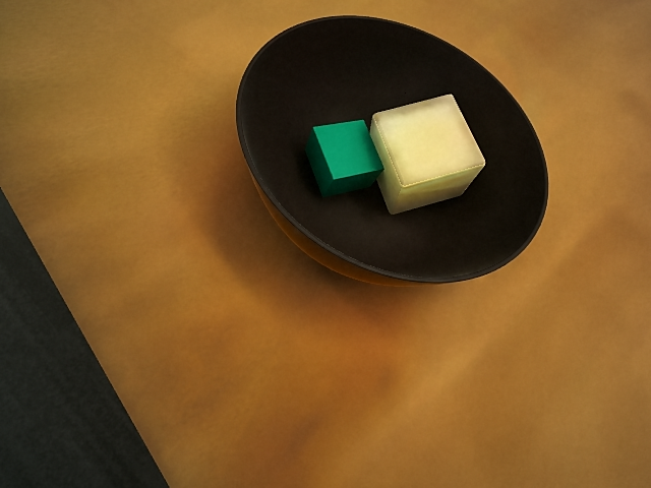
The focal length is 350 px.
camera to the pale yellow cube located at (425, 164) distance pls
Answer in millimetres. About 199 millimeters
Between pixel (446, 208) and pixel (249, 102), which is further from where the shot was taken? Pixel (446, 208)
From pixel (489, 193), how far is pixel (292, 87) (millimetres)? About 142 millimeters
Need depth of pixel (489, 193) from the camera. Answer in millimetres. About 222 millimeters
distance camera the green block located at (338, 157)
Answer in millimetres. About 210 millimeters
